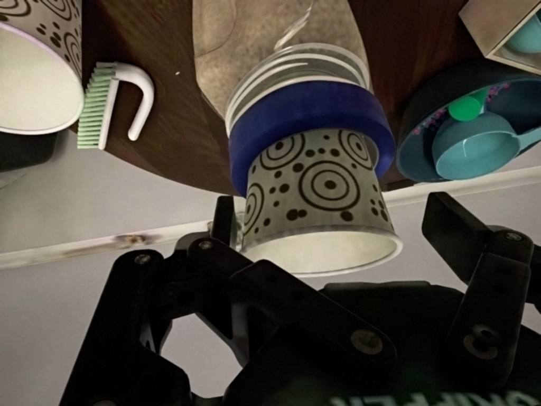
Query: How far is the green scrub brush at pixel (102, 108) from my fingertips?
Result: Estimated at 0.274 m.
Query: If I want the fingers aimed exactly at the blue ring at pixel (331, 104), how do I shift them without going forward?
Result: About 0.004 m to the right and 0.040 m up.
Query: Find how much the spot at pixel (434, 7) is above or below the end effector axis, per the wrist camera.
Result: Moving 0.089 m up aligns it.
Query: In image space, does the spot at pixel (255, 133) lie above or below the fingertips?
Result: The spot at pixel (255, 133) appears above the fingertips in the photo.
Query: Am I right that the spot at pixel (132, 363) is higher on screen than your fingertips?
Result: No.
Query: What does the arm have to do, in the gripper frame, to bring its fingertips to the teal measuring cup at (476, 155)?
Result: The TCP reaches the teal measuring cup at (476, 155) after a tool-frame translation of 0.257 m to the right, 0.077 m down and 0.275 m forward.
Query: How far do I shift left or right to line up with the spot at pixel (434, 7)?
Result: Looks like 0.133 m to the right.
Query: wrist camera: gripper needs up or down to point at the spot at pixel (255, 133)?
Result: Direction: up.
